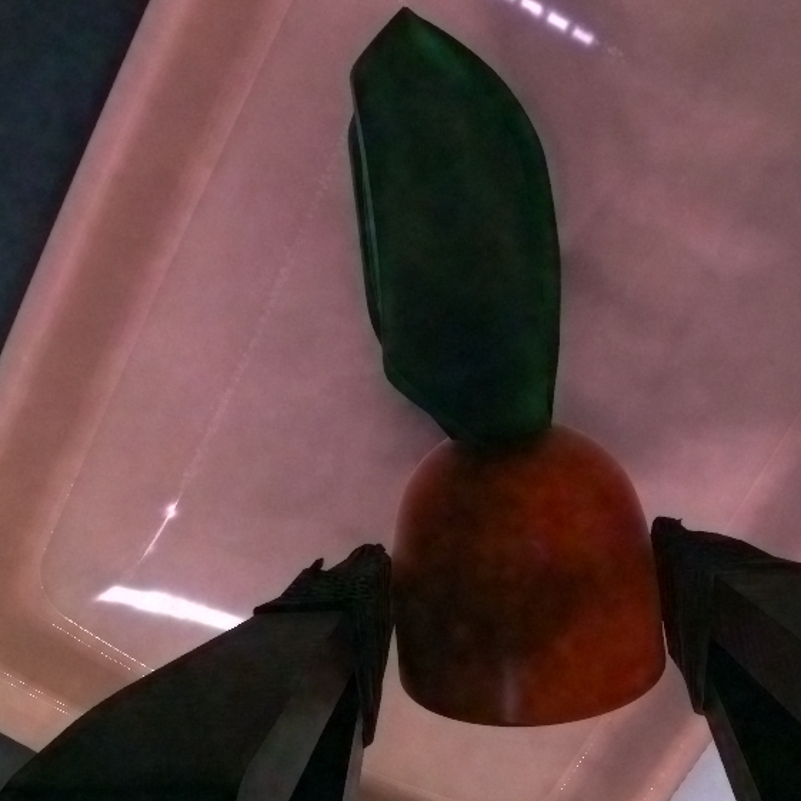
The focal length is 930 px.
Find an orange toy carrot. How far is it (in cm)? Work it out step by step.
Pixel: (556, 537)
Edges: (473, 53), (538, 726)
Size in pixels = √((538 - 473)² + (726 - 53)²) = 676 px
Physical size ≈ 9.0 cm
Depth = focal length × physical size / size in pixels = 930 × 9.0 / 676 = 12.4 cm
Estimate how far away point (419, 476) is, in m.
0.129
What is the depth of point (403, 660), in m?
0.132
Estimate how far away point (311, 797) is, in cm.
11.7
